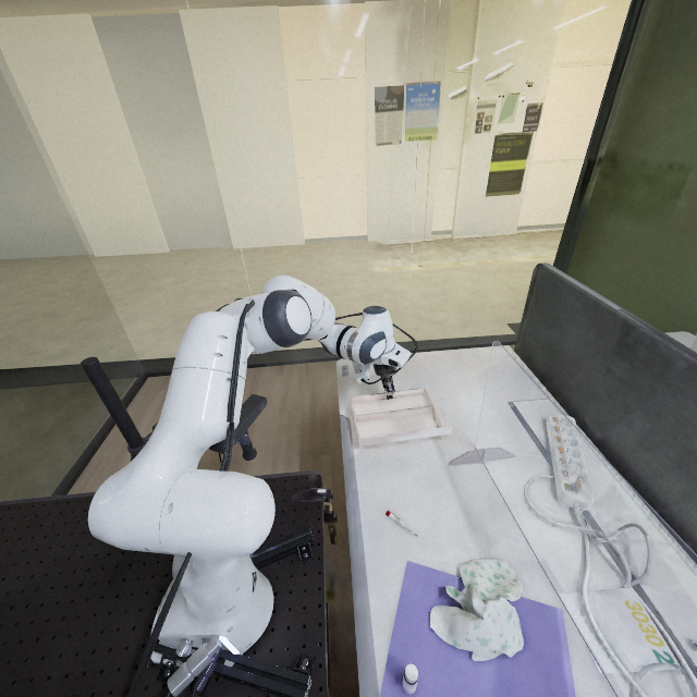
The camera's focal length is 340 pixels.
The depth at the green patterned cloth at (x=491, y=583) is 28 in.
The depth at the divided tray at (x=391, y=426) is 43 in.
The depth at point (x=451, y=632) is 26 in.
The depth at point (x=264, y=676) is 23 in.
The depth at point (x=219, y=577) is 20 in.
The depth at point (x=575, y=271) is 87 in.
Seen from the camera, point (x=602, y=687) lies at a depth of 23 in.
